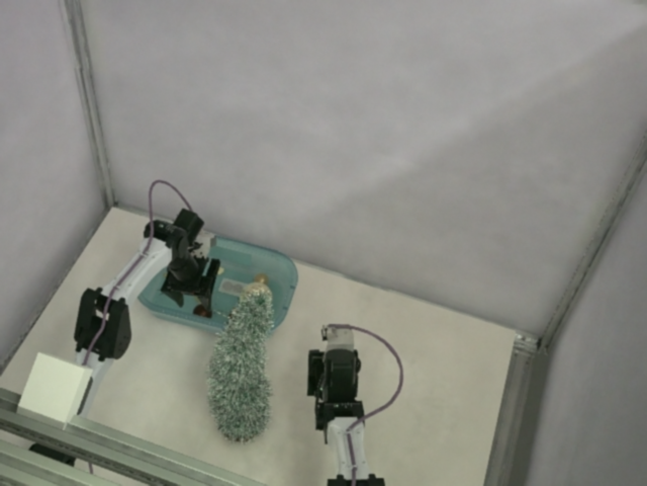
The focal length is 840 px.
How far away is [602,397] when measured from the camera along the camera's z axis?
1401 millimetres

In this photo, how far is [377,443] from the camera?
1879 millimetres

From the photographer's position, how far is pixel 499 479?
1.870 m

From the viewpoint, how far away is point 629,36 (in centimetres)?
144.8

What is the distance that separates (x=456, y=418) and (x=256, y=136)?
793 mm

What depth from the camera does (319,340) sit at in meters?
2.039

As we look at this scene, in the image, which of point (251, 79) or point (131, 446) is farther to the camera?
point (251, 79)

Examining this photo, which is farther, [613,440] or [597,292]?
[597,292]

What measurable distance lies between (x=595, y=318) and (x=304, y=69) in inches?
30.37

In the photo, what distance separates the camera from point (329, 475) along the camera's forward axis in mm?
1825

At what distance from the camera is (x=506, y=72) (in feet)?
5.190

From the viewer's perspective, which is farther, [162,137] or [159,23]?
[162,137]

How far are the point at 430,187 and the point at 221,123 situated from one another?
1.636 ft

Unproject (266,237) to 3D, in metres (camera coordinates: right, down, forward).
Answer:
(-0.149, -0.014, 2.194)

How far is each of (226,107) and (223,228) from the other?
16.81 inches

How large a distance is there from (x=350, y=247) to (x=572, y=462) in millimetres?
827

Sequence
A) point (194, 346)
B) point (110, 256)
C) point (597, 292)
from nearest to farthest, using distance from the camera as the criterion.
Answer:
point (597, 292)
point (194, 346)
point (110, 256)

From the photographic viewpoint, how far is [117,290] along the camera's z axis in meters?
1.646

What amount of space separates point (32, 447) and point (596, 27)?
131.6cm

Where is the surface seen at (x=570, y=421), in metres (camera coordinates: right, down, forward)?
(0.469, 0.338, 1.597)

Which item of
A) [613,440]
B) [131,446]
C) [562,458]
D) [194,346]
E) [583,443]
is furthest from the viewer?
[194,346]

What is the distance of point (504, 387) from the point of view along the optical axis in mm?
2019

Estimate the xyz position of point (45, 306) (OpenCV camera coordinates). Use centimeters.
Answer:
(-68.3, 15.6, 207.3)
